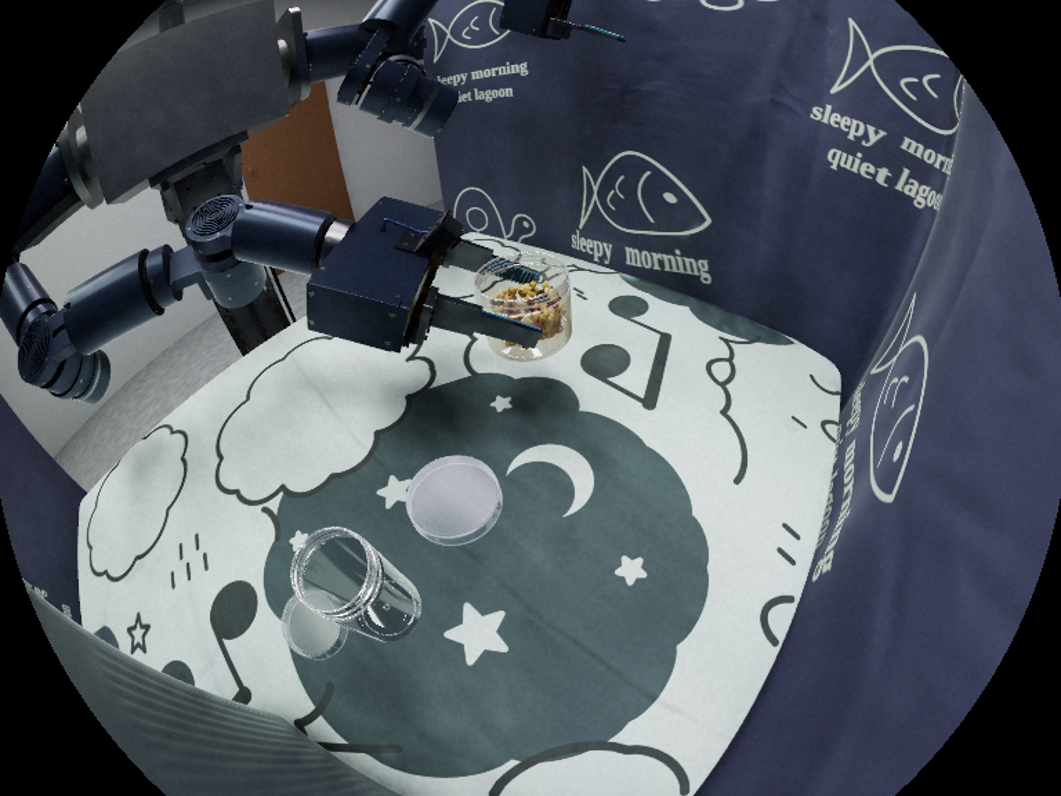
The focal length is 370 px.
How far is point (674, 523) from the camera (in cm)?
29.0
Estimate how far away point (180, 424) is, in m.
0.40
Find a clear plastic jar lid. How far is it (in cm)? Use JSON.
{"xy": [453, 485], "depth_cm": 31.2}
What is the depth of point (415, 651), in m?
0.22
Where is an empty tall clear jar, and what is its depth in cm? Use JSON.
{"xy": [339, 561], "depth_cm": 22.5}
